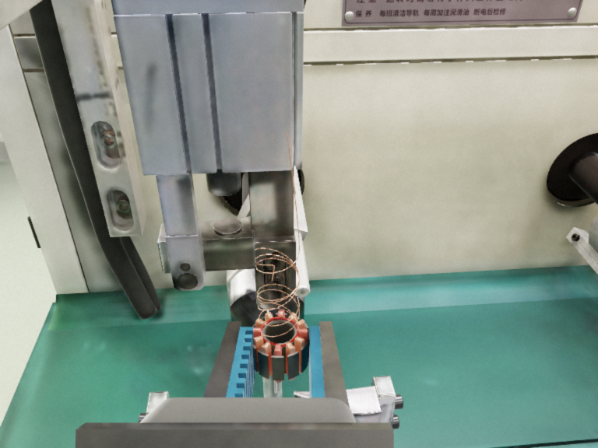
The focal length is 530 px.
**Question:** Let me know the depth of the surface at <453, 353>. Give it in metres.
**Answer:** 0.416 m

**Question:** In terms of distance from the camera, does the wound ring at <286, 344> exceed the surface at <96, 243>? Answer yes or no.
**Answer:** no

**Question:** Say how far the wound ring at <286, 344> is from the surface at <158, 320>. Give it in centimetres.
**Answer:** 32.3 cm

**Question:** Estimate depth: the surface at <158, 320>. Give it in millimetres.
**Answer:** 444 mm

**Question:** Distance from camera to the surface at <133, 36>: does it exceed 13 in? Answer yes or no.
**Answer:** no

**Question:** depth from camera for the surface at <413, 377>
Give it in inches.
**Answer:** 15.6 in

